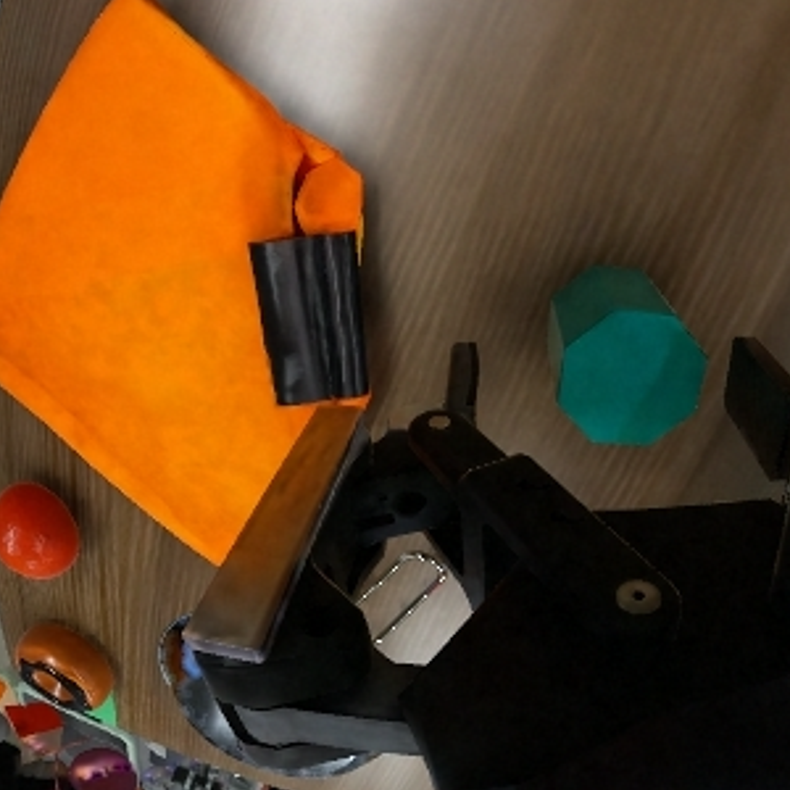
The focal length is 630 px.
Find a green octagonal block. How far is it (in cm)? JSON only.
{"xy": [620, 375], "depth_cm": 15.6}
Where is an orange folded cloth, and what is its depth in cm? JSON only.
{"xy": [193, 364], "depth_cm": 18.1}
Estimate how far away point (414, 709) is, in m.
0.068
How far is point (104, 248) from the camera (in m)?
0.165
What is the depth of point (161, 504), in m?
0.207
